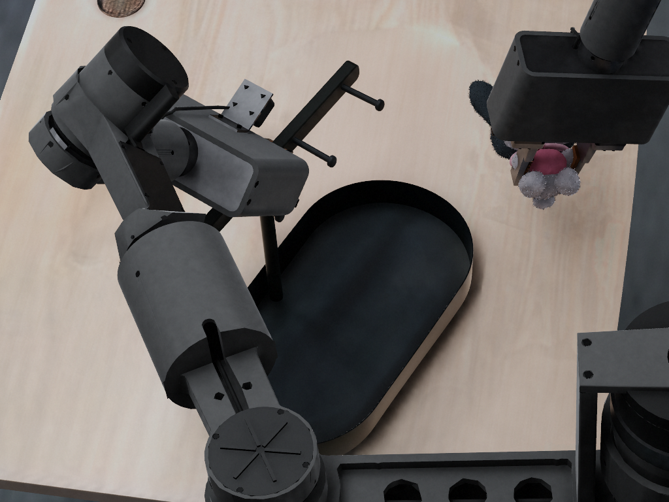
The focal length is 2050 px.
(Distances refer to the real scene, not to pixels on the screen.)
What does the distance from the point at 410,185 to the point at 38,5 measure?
17.70 inches

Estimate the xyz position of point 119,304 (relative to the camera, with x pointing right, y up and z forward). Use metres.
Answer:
(-0.188, -0.047, 1.801)

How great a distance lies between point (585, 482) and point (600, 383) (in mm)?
95

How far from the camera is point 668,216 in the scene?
263.9cm

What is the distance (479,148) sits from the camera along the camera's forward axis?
6.222 ft

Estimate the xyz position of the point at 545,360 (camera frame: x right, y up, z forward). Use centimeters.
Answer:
(18.0, -9.3, 175.2)

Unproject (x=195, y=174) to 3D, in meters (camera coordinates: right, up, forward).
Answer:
(-0.102, 0.056, 1.505)

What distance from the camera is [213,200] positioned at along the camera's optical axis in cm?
149.9

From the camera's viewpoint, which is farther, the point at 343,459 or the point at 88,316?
the point at 88,316

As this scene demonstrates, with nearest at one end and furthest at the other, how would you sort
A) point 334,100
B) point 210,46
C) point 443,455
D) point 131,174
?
point 443,455 < point 131,174 < point 334,100 < point 210,46

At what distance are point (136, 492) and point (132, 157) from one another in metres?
0.450

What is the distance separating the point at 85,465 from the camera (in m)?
1.702

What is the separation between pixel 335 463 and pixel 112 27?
0.881m

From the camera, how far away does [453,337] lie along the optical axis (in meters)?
1.769

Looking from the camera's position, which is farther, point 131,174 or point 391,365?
point 391,365

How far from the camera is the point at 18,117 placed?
193.5cm

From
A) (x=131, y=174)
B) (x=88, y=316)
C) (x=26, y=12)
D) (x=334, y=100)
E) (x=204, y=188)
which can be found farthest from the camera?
(x=26, y=12)

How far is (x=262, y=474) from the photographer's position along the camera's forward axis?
1169 millimetres

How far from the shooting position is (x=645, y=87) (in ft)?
5.334

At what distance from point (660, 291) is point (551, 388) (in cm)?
86.6

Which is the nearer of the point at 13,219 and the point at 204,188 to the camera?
the point at 204,188

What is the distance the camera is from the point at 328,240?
182.8cm

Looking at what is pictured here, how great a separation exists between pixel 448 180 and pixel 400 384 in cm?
24.0
